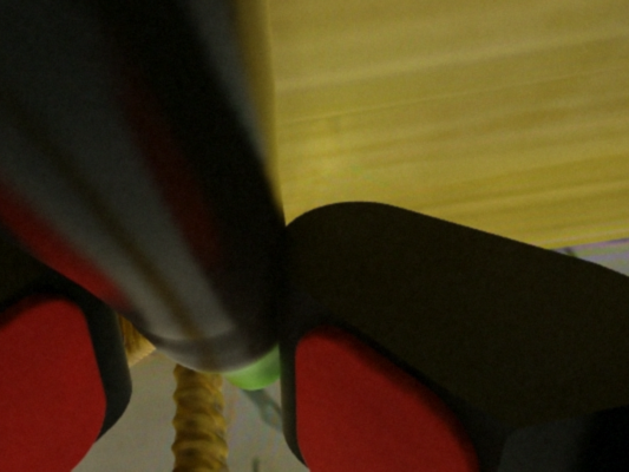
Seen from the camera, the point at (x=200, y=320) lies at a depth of 96 mm.
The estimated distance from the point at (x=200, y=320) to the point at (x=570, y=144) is 271 mm.
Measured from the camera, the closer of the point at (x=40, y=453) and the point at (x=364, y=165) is the point at (x=40, y=453).
